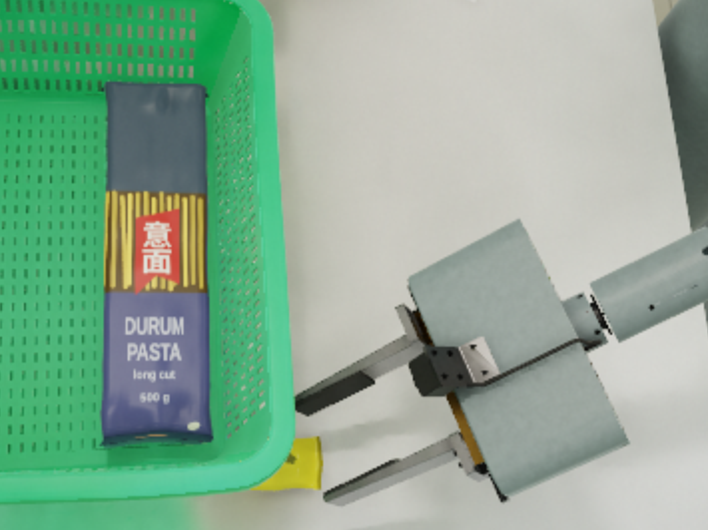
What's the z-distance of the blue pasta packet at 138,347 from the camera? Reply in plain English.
In this image, the depth of the blue pasta packet at 138,347 is roughly 29.3 inches.
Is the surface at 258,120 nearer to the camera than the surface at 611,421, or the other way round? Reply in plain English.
Depth-wise, of the surface at 611,421 and the surface at 258,120, the nearer is the surface at 611,421.
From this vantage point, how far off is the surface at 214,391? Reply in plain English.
The distance from the camera to the surface at 214,391 is 30.8 inches.
